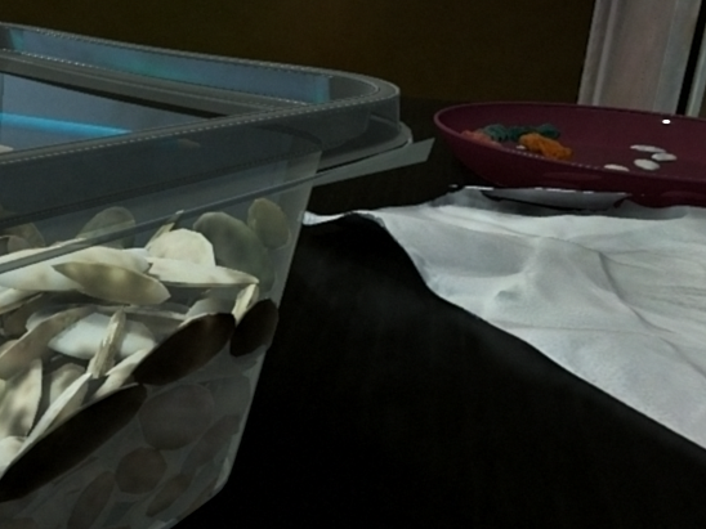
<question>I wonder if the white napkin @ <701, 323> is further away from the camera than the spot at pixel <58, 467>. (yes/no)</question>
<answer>Yes.</answer>
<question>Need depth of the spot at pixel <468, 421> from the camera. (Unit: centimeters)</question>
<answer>15.4</answer>
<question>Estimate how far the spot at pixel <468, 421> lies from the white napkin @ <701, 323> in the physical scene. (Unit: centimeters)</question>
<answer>9.0</answer>
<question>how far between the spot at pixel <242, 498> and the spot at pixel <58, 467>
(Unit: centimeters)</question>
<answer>4.9</answer>
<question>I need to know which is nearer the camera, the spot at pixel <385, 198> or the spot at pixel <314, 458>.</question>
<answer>spot at pixel <314, 458></answer>
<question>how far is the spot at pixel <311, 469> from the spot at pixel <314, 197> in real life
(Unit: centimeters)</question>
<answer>17.8</answer>
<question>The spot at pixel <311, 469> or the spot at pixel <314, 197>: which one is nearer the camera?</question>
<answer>spot at pixel <311, 469></answer>
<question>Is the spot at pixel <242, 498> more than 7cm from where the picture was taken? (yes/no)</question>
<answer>Yes.</answer>
